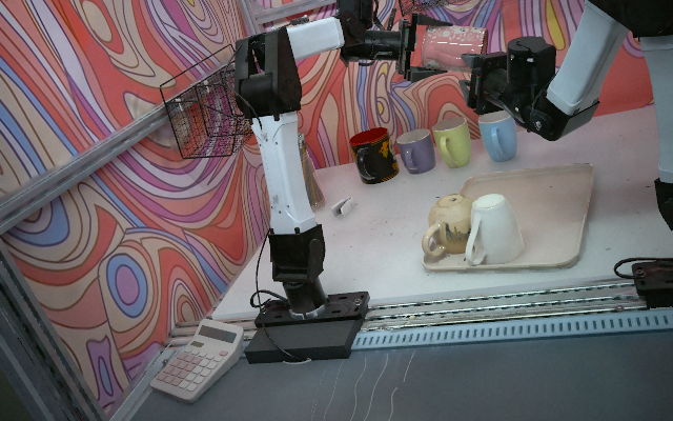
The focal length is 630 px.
how far is the purple mug @ column 409, row 145 from the calculator @ column 206, row 355 in real life Approximately 71.6 cm
Is the purple mug @ column 409, row 145 less than 320 cm away from where the picture was taken? Yes
Find the distance between the white mug @ column 496, row 221 and the camera. Approximately 104.1 cm
How big is the depth gap between the large black mug @ column 379, row 148 and the spot at column 86, row 405? Approximately 57.5 cm
Can you tell how far the calculator @ column 206, row 355 is from the camera? Approximately 107.0 cm
Relative to the camera, is the spot at column 576, row 341 nearer than the spot at column 484, row 221? Yes
